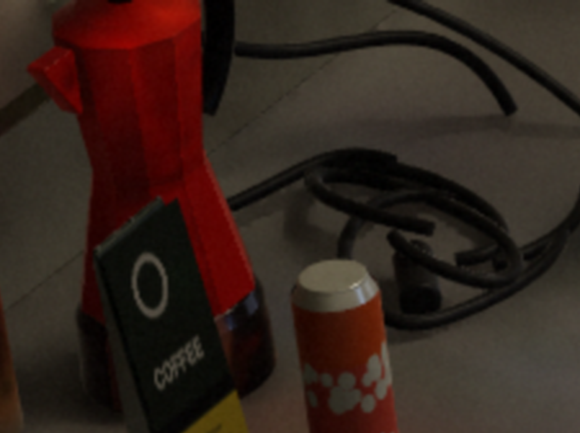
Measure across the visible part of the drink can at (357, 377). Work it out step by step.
Real size ≈ 4.5 cm
Edge pixels: (302, 385), (388, 373)
Apparent size = √((388 − 302)² + (385 − 373)²) = 87 px
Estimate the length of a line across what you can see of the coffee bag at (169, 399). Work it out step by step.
Real size ≈ 5.9 cm
Edge pixels: (124, 414), (231, 381)
Apparent size = √((231 − 124)² + (414 − 381)²) = 112 px
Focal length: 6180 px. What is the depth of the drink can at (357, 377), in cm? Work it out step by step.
Distance from the camera = focal length × real size / apparent size = 6180 × 4.5 / 87 = 319.7 cm
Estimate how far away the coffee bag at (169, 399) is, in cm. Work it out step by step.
Distance from the camera = focal length × real size / apparent size = 6180 × 5.9 / 112 = 325.6 cm
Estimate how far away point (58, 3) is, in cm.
344.5
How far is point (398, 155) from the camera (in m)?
3.549
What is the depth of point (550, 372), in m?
3.309
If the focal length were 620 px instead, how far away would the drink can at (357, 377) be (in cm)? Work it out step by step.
Distance from the camera = focal length × real size / apparent size = 620 × 4.5 / 87 = 32.1 cm
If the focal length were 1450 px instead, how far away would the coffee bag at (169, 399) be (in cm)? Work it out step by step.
Distance from the camera = focal length × real size / apparent size = 1450 × 5.9 / 112 = 76.4 cm
